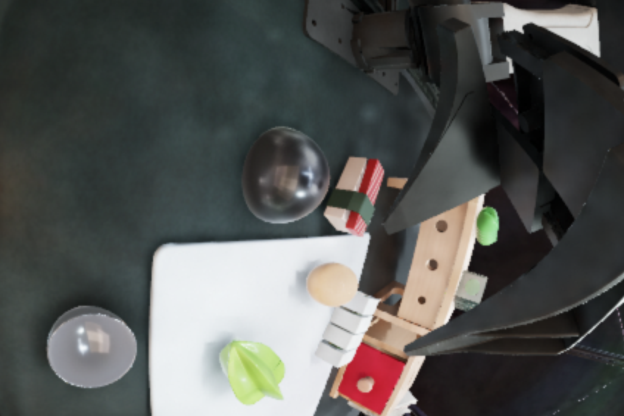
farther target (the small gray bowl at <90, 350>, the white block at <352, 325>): the white block
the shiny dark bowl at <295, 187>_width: 2.4 in
